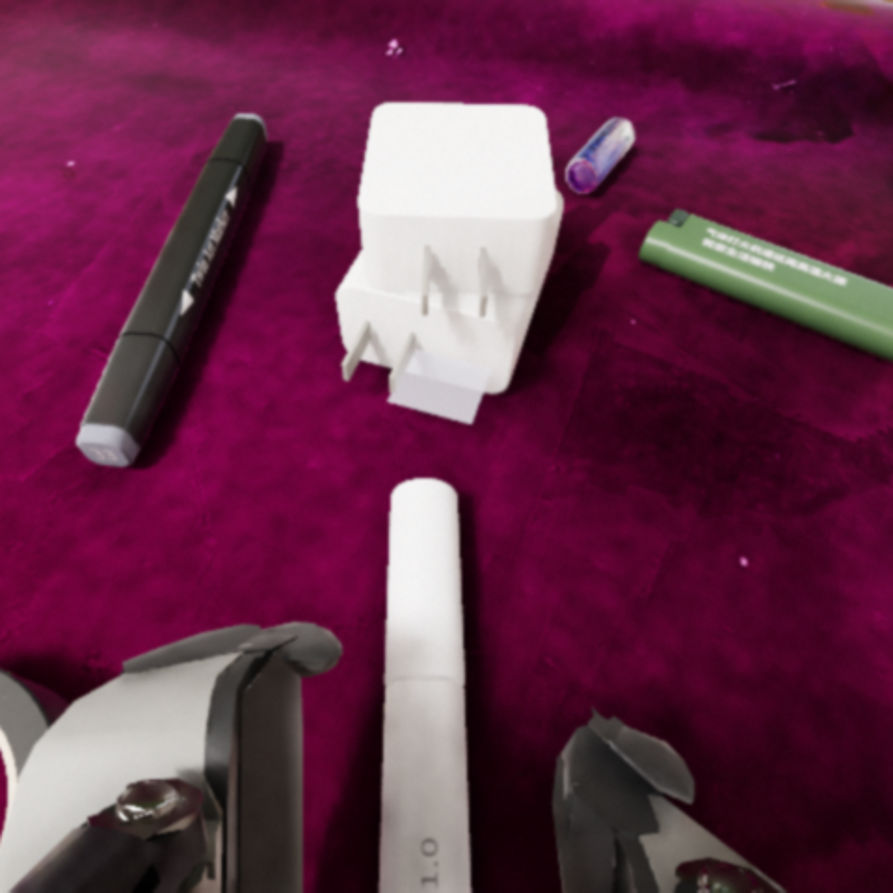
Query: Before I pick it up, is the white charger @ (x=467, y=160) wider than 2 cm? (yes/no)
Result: Yes.
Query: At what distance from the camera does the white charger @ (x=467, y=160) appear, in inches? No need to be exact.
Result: That's 6 in.
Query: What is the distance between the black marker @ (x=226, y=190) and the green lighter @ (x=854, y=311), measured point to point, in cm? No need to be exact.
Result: Straight line: 19 cm.
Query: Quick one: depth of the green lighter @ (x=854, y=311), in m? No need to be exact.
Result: 0.17 m from the camera.
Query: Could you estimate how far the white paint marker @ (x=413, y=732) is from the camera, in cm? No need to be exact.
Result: 11 cm from the camera.
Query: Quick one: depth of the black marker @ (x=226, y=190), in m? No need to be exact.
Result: Somewhere near 0.20 m.
